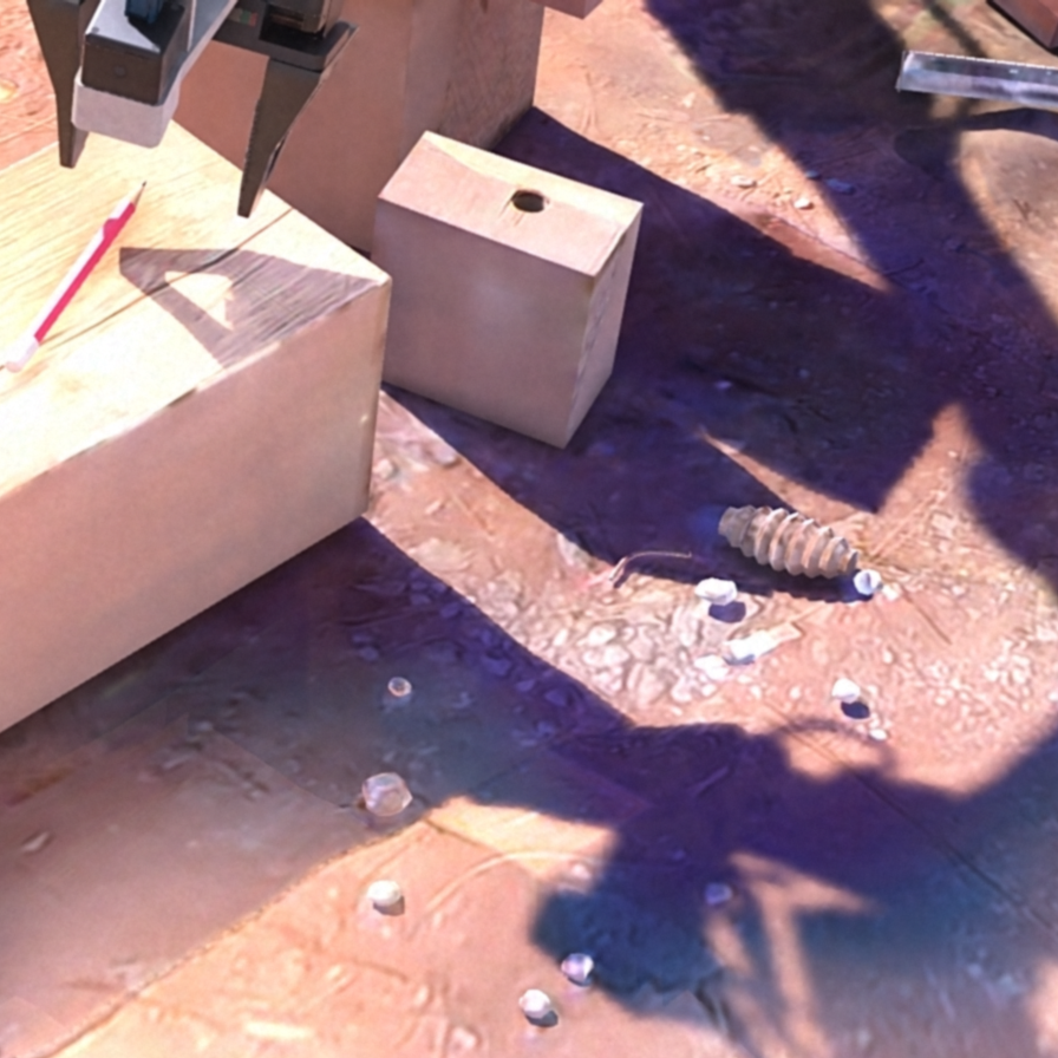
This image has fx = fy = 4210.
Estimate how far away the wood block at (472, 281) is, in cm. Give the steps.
Physical span ≈ 11.0 cm
Edges: (372, 248), (618, 331)
Apparent span = sqrt((618 - 372)^2 + (331 - 248)^2) = 260 px
Depth = focal length * physical span / apparent span = 4210 * 11.0 / 260 = 178.1 cm
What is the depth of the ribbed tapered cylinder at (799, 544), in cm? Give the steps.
Physical span ≈ 5.8 cm
Edges: (720, 522), (857, 561)
Apparent span = sqrt((857 - 720)^2 + (561 - 522)^2) = 142 px
Depth = focal length * physical span / apparent span = 4210 * 5.8 / 142 = 172.0 cm
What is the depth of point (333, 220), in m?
1.81
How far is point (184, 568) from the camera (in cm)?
161.9
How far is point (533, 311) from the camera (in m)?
1.69
